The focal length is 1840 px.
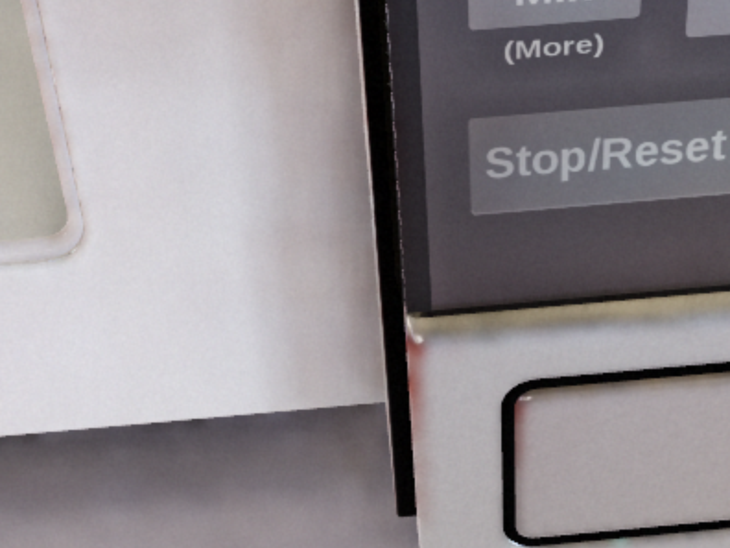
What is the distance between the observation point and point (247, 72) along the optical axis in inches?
8.27

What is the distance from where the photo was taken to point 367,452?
0.279 m

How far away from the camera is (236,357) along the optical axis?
9.43 inches

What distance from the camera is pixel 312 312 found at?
0.772 ft

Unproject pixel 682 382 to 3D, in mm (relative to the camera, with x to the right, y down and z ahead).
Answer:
(35, 12, 203)

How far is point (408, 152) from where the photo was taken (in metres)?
0.183

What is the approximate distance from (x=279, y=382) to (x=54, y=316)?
1.22 inches

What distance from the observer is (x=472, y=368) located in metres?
0.199

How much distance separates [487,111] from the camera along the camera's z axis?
180 mm

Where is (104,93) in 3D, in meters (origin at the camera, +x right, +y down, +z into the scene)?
(-0.030, -0.021, 0.211)

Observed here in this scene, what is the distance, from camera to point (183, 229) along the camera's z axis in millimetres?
225

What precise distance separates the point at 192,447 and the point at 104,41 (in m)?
0.092

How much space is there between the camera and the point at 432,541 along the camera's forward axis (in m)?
0.218

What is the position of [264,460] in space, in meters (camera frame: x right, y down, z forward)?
(-0.015, 0.028, 0.279)
